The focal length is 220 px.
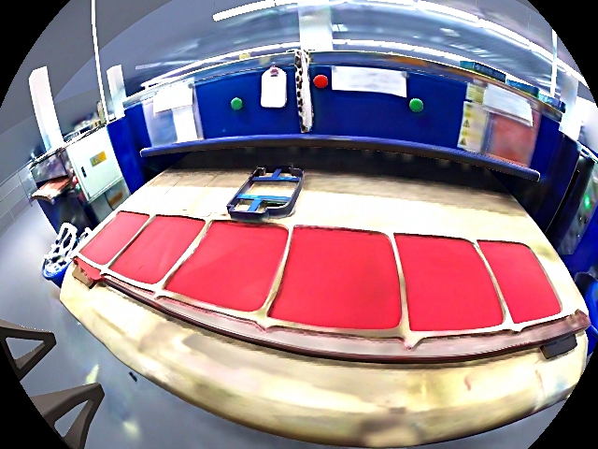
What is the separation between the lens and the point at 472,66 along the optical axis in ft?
1.118

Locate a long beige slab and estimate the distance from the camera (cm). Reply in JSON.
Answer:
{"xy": [375, 408], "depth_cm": 20.2}

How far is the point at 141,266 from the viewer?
1.286 feet

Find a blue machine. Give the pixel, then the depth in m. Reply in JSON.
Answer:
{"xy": [361, 123], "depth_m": 0.522}

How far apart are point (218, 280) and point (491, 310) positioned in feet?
1.609

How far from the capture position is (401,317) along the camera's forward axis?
0.281 m

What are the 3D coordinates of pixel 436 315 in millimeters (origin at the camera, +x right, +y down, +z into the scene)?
(214, 141, 277)

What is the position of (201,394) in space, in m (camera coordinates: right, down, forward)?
(-0.137, 0.237, 0.224)

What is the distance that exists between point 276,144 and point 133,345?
1.908 feet

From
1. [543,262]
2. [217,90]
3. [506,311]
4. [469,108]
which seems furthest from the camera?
[217,90]

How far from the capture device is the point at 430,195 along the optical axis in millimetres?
528

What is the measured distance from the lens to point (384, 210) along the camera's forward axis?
486mm

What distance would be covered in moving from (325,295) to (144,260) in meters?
0.395

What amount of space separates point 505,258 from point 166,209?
876 millimetres

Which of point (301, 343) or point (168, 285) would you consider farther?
point (168, 285)

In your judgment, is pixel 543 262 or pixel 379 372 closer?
pixel 379 372

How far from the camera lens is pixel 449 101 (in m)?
0.414

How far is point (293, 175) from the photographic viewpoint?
0.640 meters

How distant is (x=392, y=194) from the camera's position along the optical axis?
0.540 metres
